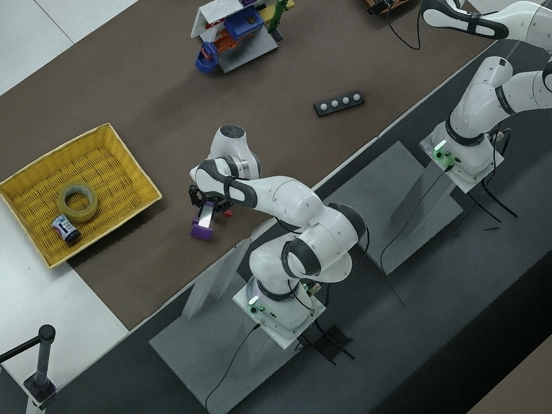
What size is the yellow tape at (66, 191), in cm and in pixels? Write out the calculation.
Real size ≈ 12.0 cm
Opposite edges: (77, 180), (77, 222)
Size in the image = 222 - 180 = 42 px
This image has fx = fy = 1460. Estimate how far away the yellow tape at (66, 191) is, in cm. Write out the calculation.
Depth = focal length × real size / size in the image = 1460 × 12.0 / 42 = 417.1 cm
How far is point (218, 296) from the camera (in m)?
4.889
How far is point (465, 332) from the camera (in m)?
5.127
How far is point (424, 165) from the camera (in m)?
5.348
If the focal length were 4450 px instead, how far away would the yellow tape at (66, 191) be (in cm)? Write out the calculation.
Depth = focal length × real size / size in the image = 4450 × 12.0 / 42 = 1271.4 cm
